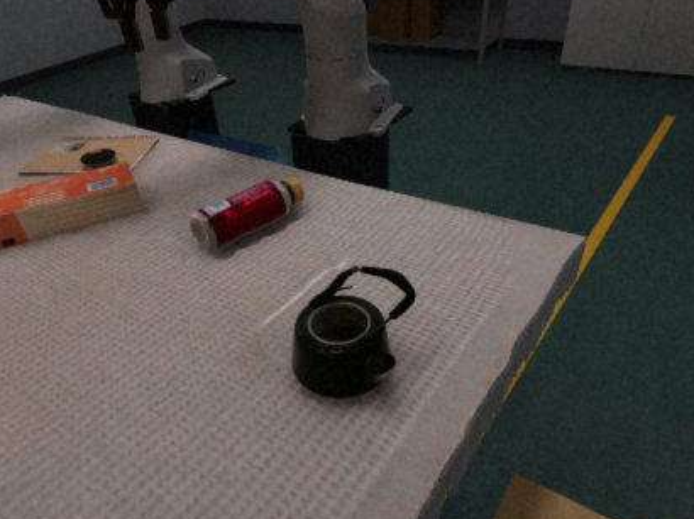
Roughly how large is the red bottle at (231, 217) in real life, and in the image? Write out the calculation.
Real size ≈ 15.0 cm
Edges: (194, 236), (291, 189)
Size in the image = √((291 - 194)² + (236 - 189)²) = 108 px
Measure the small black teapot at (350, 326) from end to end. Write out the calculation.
Real size ≈ 13.4 cm
Edges: (329, 397), (368, 267)
Size in the image = √((368 - 329)² + (397 - 267)²) = 136 px
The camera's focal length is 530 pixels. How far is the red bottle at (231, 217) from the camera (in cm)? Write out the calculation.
Depth = focal length · real size / size in the image = 530 · 15.0 / 108 = 73.6 cm
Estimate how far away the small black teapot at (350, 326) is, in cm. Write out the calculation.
Depth = focal length · real size / size in the image = 530 · 13.4 / 136 = 52.2 cm
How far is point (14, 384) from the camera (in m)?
0.534
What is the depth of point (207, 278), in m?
0.659
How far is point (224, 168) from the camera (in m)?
0.920
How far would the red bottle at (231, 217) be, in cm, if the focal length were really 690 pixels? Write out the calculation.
Depth = focal length · real size / size in the image = 690 · 15.0 / 108 = 95.8 cm
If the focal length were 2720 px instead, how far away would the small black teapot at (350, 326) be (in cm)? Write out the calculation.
Depth = focal length · real size / size in the image = 2720 · 13.4 / 136 = 268.0 cm
